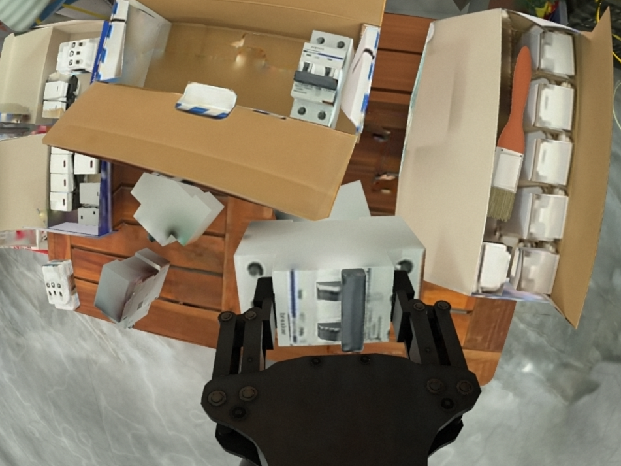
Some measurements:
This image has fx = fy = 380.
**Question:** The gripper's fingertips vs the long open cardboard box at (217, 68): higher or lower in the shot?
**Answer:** Lower

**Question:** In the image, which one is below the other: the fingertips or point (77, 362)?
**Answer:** Point (77, 362)

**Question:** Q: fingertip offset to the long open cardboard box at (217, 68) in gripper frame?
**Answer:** Left by 11.4 cm; up by 6.6 cm; forward by 30.3 cm

